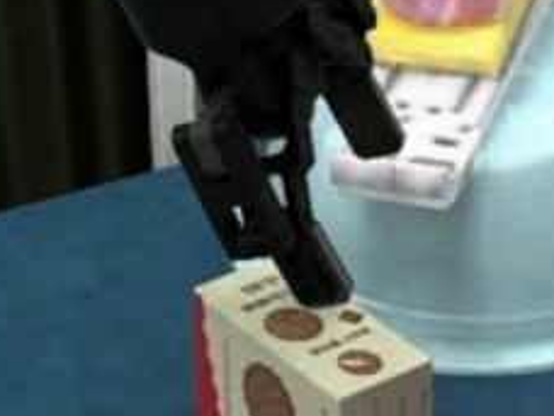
Has the surface at [443, 300] got more than 3 m of space between it and the camera? (Y/N)
Answer: N.
Seen from the camera, which is farther off, the surface at [229, 57] or the surface at [504, 322]?
Answer: The surface at [504, 322].
is the camera less than 0.45 m away from the surface at [202, 66]
(Y/N)
Answer: N.
What's the as-the-crow-flies distance from the surface at [195, 149] to the surface at [465, 147], in meters?
Answer: 0.3 m.
What's the camera's distance to the surface at [465, 147], in meters?
Answer: 1.4 m.
If I'm looking through this camera, how far away is the surface at [195, 149], in meters?
Answer: 1.1 m.
